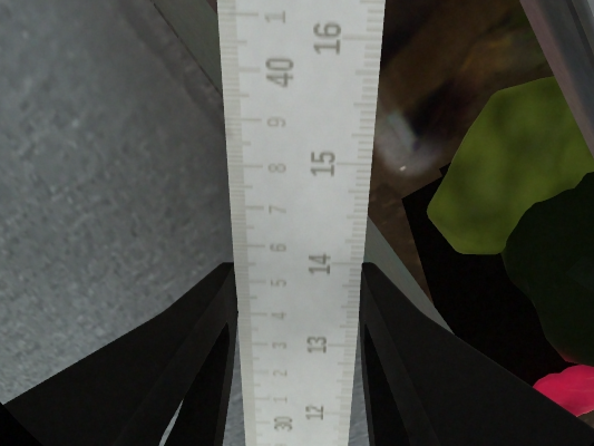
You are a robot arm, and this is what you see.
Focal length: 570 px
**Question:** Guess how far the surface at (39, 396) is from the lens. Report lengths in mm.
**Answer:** 72

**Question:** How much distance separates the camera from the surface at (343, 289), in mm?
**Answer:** 134

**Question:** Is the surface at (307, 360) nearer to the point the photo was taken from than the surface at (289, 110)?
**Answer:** Nope.

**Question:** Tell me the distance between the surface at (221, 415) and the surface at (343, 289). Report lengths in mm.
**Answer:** 39

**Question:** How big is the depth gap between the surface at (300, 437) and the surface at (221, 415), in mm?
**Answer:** 45

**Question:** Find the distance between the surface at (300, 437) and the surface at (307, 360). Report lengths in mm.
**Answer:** 31

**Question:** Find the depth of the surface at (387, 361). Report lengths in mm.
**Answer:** 93

